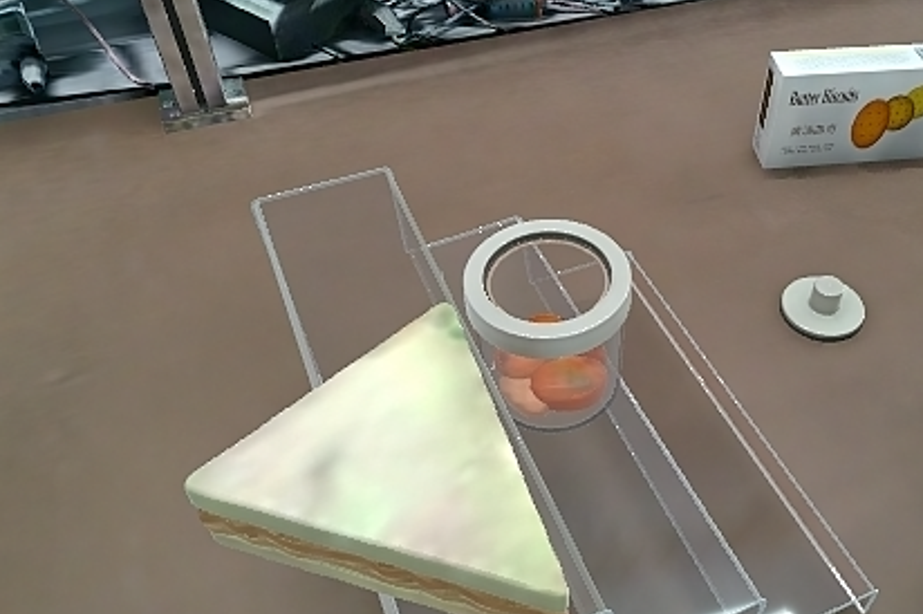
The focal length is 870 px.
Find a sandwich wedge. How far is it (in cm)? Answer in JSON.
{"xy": [422, 527], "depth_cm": 29.7}
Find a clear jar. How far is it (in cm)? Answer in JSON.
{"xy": [536, 366], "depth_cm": 40.4}
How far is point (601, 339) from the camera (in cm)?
40.0
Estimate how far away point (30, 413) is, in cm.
56.2
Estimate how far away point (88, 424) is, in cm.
55.7
